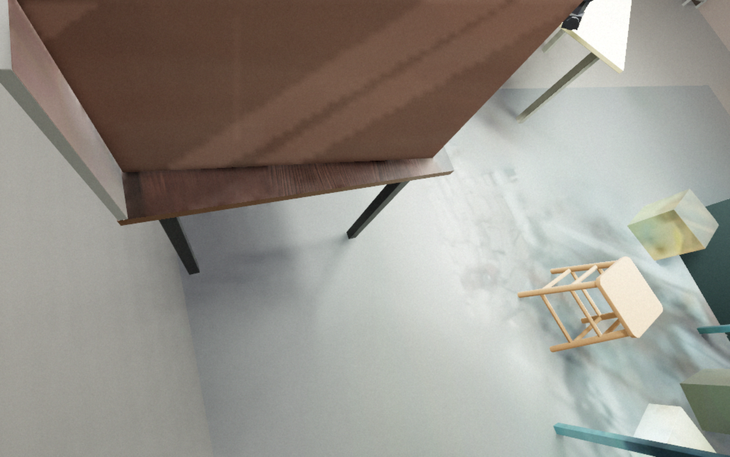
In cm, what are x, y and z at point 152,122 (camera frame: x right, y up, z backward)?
(-37.1, 18.5, -57.6)

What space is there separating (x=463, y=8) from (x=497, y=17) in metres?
0.076

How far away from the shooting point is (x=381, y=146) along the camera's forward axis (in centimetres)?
85.9

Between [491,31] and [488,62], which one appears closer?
[491,31]

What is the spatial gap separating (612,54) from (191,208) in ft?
6.928

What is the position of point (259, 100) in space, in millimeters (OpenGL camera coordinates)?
(-188, 229, -590)

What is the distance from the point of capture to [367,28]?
0.503 m

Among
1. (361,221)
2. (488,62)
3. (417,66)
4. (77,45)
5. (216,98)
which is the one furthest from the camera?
(361,221)

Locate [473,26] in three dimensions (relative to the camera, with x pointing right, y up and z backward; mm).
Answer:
(182, 337, -552)

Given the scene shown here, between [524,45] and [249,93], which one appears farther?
[524,45]

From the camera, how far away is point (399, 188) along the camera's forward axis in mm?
1161

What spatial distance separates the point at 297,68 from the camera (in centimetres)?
54.3

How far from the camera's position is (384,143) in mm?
845

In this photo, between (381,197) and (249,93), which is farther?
(381,197)

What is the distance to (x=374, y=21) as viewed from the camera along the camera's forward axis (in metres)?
0.493

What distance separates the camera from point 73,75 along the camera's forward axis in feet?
1.494

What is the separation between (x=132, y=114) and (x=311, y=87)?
301mm

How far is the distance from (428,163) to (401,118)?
10.40 inches

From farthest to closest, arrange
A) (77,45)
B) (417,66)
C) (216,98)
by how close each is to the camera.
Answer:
1. (417,66)
2. (216,98)
3. (77,45)

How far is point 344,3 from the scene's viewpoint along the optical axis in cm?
45.5

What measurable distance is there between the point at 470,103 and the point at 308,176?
0.427 metres

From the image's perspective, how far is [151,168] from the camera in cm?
70.2

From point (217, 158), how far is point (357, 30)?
1.350 feet
